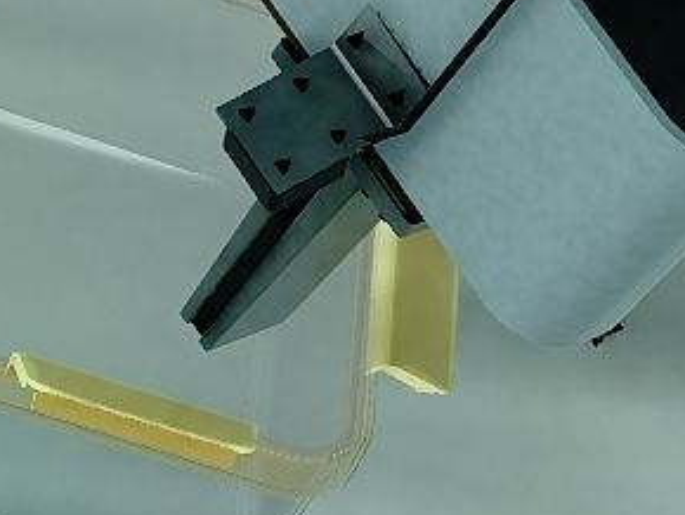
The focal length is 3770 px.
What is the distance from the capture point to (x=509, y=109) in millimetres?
892

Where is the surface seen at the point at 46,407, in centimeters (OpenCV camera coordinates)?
(-7.6, 3.8, 96.3)

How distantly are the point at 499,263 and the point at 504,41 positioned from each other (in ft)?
0.186

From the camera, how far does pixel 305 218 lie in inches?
38.04

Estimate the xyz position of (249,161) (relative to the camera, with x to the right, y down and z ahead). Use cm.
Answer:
(-2.3, -2.3, 91.7)

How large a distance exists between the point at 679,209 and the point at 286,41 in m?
0.127

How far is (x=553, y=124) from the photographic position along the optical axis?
883 millimetres

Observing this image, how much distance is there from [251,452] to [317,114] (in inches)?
4.04

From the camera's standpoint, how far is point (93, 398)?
962 mm

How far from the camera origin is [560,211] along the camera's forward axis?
88.9cm

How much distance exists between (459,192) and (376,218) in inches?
2.98

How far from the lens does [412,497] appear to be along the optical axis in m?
1.110

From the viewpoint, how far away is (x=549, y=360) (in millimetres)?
1174

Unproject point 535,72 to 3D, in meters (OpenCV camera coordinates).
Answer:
(0.045, -0.043, 0.883)

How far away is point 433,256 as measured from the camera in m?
1.068

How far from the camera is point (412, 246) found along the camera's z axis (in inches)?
41.89
